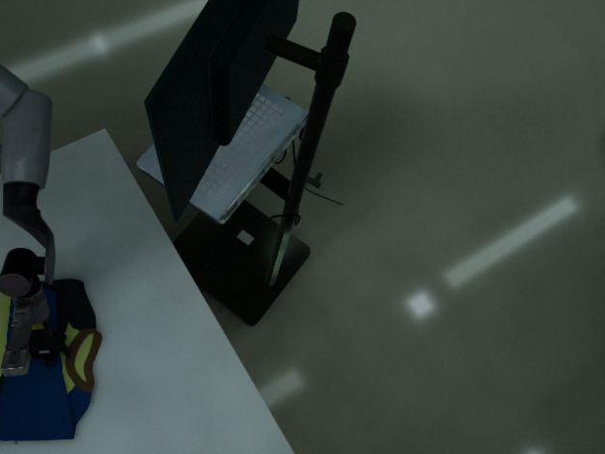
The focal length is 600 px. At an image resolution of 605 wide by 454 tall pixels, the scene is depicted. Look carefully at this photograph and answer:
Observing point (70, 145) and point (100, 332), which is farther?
point (70, 145)

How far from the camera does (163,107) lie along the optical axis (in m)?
0.734

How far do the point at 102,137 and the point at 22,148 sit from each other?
1.270 ft

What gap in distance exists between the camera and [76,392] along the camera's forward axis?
1.282m

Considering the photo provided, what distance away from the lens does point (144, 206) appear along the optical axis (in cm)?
146.1

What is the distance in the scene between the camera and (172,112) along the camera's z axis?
2.529 feet

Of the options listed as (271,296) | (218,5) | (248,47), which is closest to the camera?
(218,5)

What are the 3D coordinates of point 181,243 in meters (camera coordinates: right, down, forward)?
(-0.426, 0.058, 2.099)

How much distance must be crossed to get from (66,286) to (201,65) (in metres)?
0.765

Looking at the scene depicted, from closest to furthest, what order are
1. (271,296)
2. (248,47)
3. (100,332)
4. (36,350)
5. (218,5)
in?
(218,5)
(248,47)
(36,350)
(100,332)
(271,296)

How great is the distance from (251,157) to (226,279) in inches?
30.48

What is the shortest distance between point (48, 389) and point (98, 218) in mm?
401

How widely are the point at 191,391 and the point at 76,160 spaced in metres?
0.632

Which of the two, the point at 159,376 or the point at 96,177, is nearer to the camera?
the point at 159,376

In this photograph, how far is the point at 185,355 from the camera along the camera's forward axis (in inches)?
53.12

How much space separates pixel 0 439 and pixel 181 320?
432 mm

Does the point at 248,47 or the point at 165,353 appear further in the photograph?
the point at 165,353

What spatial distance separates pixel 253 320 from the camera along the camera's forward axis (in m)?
2.037

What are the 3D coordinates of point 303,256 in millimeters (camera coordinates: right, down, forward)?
(4, 104, 2148)

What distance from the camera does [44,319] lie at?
3.917ft

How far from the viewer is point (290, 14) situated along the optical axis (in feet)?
3.470

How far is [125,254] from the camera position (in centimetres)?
141.2

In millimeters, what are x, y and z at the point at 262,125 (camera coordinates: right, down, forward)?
(-98, -243, 1433)
